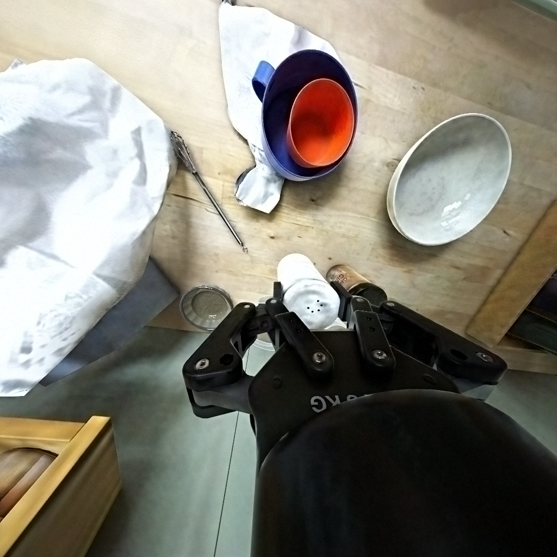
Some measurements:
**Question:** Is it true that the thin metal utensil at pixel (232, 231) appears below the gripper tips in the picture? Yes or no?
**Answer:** No

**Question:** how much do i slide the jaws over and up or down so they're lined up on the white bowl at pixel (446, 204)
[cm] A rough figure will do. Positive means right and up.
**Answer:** 23, 8

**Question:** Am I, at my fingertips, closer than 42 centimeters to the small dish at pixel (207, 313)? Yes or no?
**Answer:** Yes

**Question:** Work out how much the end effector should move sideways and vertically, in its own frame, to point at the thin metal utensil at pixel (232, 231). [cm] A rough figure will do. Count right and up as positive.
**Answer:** -9, 4

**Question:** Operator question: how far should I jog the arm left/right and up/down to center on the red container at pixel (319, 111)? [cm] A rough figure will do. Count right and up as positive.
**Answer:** 3, 19

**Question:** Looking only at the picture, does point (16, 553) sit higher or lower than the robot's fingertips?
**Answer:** Lower

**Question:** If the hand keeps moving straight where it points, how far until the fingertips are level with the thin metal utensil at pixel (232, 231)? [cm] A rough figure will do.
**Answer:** 12

